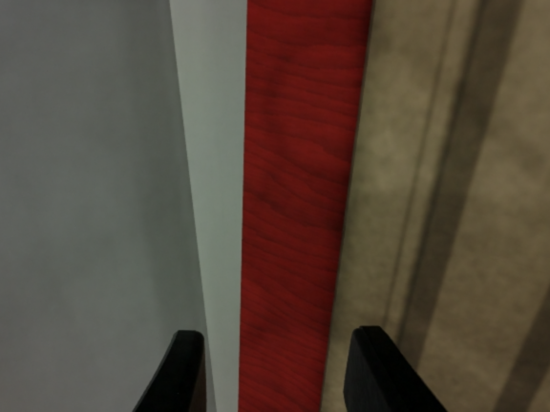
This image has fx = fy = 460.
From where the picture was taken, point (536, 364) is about 11.0 cm away.
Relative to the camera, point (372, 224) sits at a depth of 11.1 cm.
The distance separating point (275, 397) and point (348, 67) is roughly 12.3 cm.
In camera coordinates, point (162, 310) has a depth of 31.1 cm.
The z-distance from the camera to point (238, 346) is 33.8 cm.
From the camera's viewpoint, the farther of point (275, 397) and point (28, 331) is point (28, 331).
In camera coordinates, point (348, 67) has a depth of 10.1 cm.
